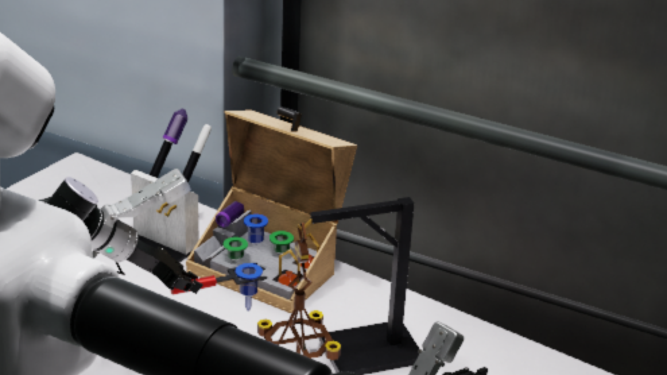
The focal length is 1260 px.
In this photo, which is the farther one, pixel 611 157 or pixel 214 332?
pixel 611 157

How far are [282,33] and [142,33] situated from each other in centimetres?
28.7

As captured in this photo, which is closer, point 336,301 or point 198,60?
point 336,301

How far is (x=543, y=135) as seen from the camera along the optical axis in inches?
91.42

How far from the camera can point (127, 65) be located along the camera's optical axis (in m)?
2.62

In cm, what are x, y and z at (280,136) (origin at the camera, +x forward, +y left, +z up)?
(228.8, 9.5, 9.2)

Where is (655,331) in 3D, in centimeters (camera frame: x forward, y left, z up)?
(238.9, -61.5, -27.4)

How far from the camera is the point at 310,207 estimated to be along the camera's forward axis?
226.9 cm

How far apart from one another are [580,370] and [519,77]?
0.60m

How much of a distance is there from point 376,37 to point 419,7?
12.1cm

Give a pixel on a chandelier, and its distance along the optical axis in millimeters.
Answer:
(270, 331), 2056 millimeters

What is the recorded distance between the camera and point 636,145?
2.36 meters

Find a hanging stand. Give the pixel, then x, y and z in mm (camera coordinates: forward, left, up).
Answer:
(382,341), at (2113, -82, -260)

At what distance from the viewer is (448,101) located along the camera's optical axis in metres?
2.49

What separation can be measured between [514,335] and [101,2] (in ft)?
3.57

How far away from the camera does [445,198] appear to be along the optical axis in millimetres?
2599

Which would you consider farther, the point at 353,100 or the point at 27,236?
the point at 353,100

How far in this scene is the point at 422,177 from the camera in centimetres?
260.2

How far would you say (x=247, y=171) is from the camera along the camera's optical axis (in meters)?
2.33
